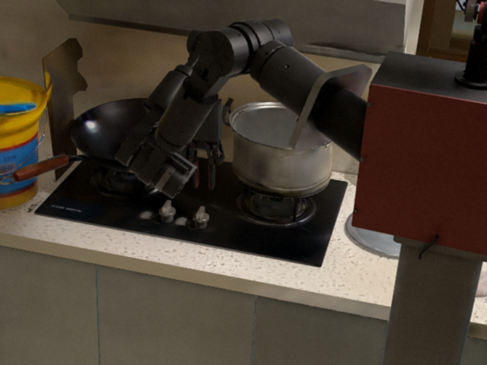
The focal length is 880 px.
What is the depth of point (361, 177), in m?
1.461
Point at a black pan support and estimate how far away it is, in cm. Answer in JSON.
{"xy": [244, 190], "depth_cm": 218.6}
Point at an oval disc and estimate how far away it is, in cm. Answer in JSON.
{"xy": [10, 108], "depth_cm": 207.9}
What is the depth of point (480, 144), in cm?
136.6
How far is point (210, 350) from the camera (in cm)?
215.2
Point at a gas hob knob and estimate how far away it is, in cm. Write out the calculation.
Position in the image: (204, 217)
Edges: (200, 206), (200, 228)
Size in pixels = 228 - 206 = 22 px
Physical size: about 5.6 cm
Depth = focal length * physical size / size in pixels = 880 * 5.6 / 22 = 224.0 cm
